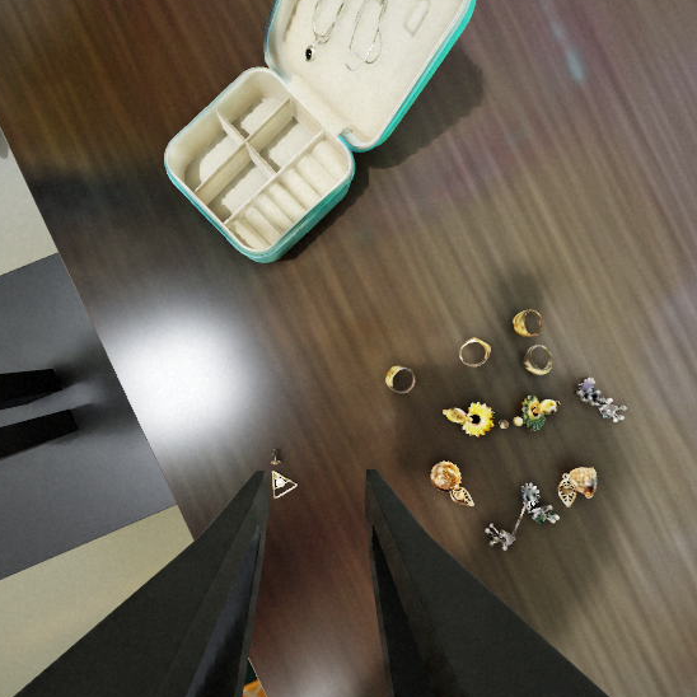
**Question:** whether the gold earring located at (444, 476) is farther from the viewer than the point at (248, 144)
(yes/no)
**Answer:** Yes.

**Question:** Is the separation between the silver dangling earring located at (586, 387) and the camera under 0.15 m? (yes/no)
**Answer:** No.

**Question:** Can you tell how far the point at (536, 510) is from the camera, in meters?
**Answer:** Looks like 0.253 m.

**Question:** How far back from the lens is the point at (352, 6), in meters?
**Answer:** It's roughly 0.185 m from the lens.

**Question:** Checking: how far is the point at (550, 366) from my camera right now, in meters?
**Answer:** It's about 0.252 m away.

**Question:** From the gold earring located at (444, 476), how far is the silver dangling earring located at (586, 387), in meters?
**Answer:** Looks like 0.119 m.

